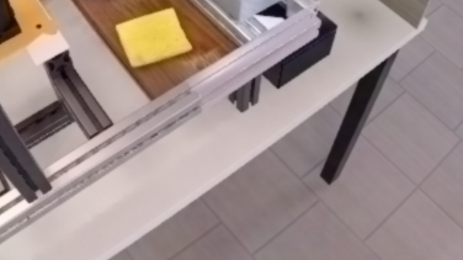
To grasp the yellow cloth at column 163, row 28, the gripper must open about 0.104m.
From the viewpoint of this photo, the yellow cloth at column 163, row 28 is 0.777m away.
